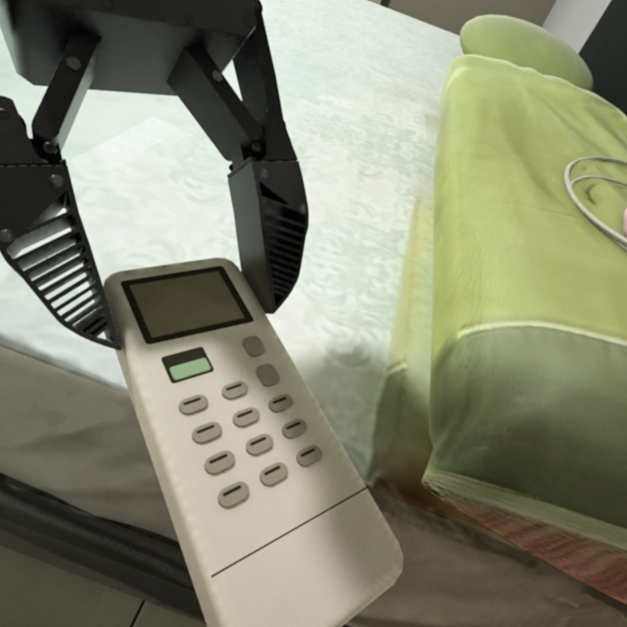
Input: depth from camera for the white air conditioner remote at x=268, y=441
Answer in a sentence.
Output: Relative to the camera, the white air conditioner remote at x=268, y=441 sits at a depth of 0.136 metres.
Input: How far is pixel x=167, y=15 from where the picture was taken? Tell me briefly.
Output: From the lens, pixel x=167, y=15 is about 0.134 metres away.
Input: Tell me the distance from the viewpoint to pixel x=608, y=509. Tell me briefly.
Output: The range from the camera to pixel x=608, y=509 is 0.180 metres.
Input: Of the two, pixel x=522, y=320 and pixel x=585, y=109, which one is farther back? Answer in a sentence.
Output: Of pixel x=522, y=320 and pixel x=585, y=109, the one farther from the camera is pixel x=585, y=109.
